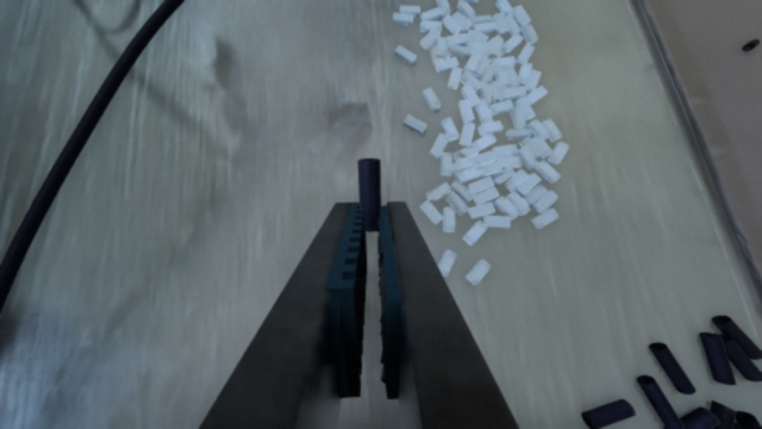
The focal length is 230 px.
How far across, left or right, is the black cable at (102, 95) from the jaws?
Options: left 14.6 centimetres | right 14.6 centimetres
left 14.6 centimetres
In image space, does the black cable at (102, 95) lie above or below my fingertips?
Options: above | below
above
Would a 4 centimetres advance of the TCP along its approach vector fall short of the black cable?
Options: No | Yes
Yes
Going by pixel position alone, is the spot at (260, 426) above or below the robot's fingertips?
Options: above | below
below
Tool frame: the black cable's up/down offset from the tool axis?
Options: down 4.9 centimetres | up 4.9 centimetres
up 4.9 centimetres
